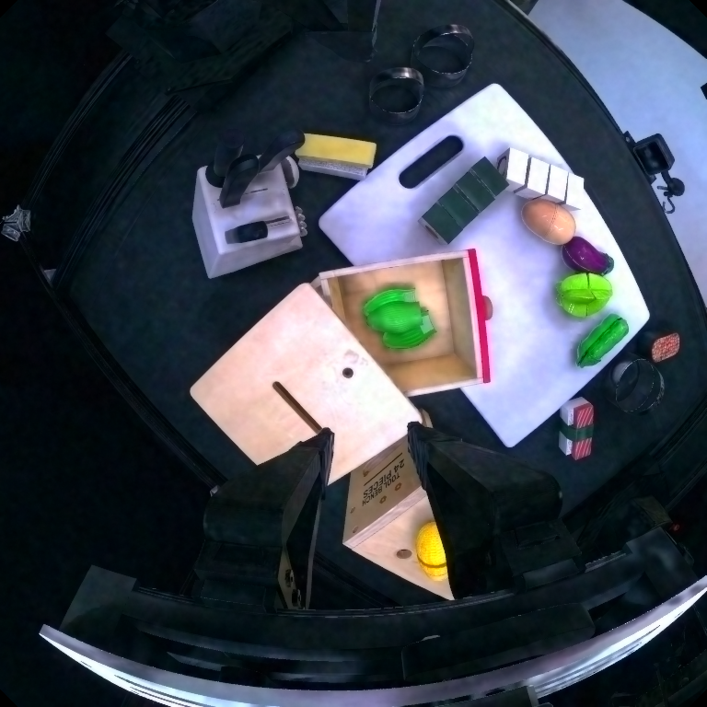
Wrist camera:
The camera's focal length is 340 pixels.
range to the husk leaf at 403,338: 0.351 m.
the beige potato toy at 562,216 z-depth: 0.271 m.
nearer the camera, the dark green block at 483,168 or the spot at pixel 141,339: The dark green block at 483,168.
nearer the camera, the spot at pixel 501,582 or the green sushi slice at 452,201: The spot at pixel 501,582.
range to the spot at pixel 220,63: 0.247 m.
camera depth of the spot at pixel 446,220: 0.288 m.
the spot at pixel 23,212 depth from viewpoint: 0.325 m.
